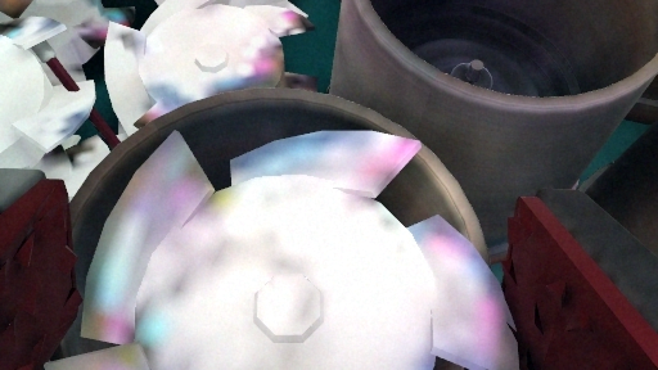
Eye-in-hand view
The estimated depth of point (359, 280) from the camera is 3 inches.
From the lens, point (252, 217) is about 3 inches away.
The estimated depth of point (594, 149) from the camera is 5 inches.
From the lens, point (30, 280) is about 2 inches away.
In camera coordinates, point (384, 296) has a depth of 3 inches.
Point (265, 202) sits 3 inches from the camera.
The actual distance between point (265, 202) and point (30, 280) is close to 1 inch.
The depth of point (464, 102) is 4 inches.
